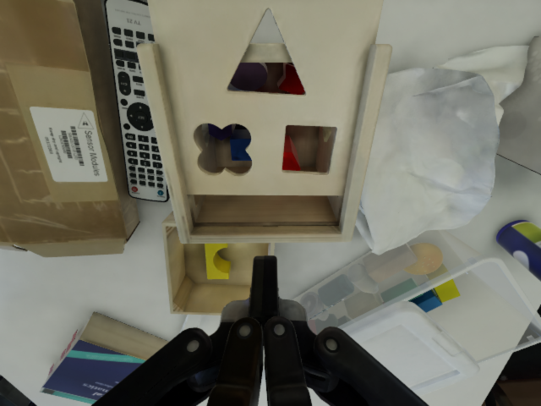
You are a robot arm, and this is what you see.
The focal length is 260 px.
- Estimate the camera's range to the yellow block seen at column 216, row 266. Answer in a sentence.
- The depth is 35.7 centimeters.
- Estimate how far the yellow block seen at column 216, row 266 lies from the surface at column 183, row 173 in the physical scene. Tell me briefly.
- Approximately 19.9 centimeters.
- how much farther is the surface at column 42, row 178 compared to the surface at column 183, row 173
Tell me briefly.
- Roughly 7.9 centimeters.
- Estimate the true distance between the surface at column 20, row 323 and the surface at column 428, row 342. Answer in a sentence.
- It comes to 68.8 centimeters.
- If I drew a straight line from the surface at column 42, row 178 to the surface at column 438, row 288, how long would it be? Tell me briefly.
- About 53.4 centimeters, straight-line.
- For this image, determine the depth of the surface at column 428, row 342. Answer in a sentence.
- I'd estimate 31.9 centimeters.
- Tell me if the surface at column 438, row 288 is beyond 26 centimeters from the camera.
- Yes.
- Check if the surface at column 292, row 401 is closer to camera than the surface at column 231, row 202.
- Yes.
